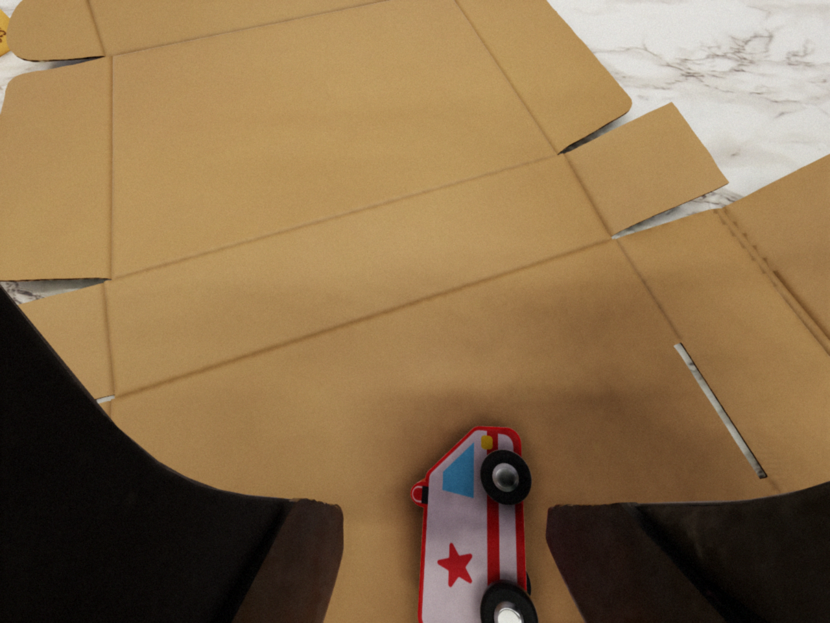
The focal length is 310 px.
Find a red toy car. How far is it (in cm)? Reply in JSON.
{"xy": [474, 488], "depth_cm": 10.8}
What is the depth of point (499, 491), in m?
0.101
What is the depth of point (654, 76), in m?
0.213
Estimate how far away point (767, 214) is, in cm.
16.2
